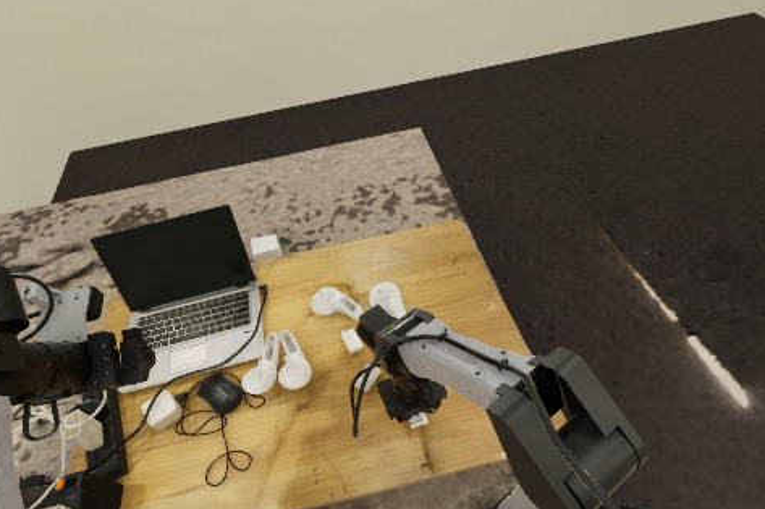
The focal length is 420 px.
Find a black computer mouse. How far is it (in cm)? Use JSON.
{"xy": [227, 401], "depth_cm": 83.7}
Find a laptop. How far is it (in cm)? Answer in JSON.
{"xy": [162, 267], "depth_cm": 95.9}
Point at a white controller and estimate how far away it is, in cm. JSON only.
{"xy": [333, 298], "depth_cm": 93.7}
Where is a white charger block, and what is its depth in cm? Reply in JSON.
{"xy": [162, 411], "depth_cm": 83.0}
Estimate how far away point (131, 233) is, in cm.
90.6
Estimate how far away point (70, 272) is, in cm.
141.7
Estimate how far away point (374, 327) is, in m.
0.615
